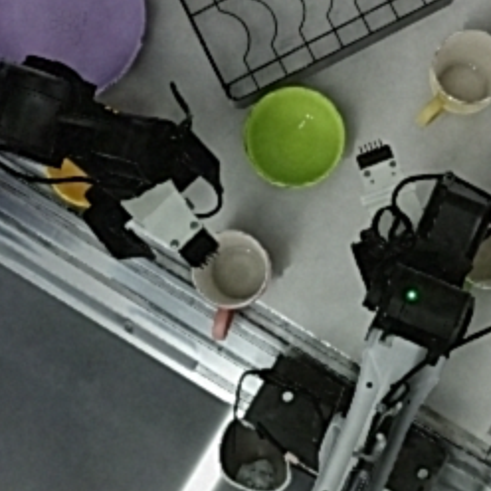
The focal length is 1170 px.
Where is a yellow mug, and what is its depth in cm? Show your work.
Location: (454, 76)
Opposite edges: (457, 112), (480, 30)
Apparent size = √((480 − 457)² + (112 − 30)²) = 85 px
Actual size ≈ 9.0 cm
Depth = focal length × actual size ÷ apparent size = 1170 × 9.0 ÷ 85 = 123.9 cm
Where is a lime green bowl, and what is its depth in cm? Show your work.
Location: (297, 123)
Opposite edges: (243, 137), (344, 137)
Apparent size = 344 − 243 = 101 px
Actual size ≈ 11.2 cm
Depth = focal length × actual size ÷ apparent size = 1170 × 11.2 ÷ 101 = 129.7 cm
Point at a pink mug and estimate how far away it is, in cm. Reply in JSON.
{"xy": [234, 286], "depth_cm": 132.5}
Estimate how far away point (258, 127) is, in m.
1.315
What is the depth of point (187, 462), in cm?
132.3
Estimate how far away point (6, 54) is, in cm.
134.5
